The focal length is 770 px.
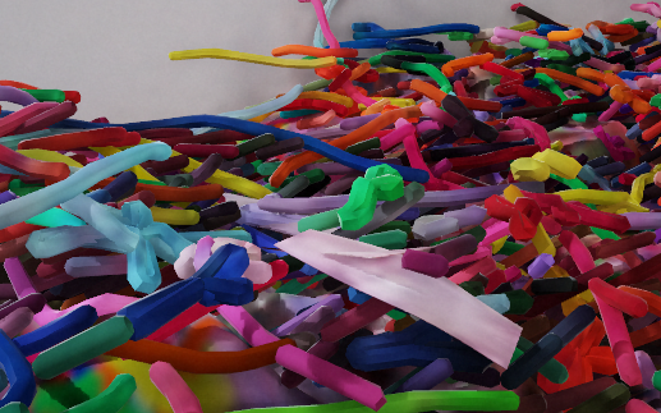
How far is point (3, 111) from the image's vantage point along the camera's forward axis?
35.1cm

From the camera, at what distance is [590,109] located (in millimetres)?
446

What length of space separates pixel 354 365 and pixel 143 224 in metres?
0.08

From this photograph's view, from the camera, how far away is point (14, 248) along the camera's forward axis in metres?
0.27

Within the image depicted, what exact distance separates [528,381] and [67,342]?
0.16 metres

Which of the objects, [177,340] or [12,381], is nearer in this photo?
[12,381]

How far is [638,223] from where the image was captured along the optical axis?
352mm

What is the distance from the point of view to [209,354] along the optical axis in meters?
0.22

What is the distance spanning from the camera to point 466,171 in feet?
1.29

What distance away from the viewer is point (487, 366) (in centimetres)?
22.8

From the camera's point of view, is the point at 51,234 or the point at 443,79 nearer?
the point at 51,234

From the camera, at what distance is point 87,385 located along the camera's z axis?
217 mm

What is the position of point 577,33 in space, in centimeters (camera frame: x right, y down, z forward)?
(16.4, -11.4, 50.4)

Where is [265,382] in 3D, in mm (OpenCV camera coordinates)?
(-19, 52, 227)

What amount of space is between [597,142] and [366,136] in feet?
0.58

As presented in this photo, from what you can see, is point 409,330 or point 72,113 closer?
point 409,330

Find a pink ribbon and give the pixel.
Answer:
(381, 274)

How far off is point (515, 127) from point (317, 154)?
0.12m
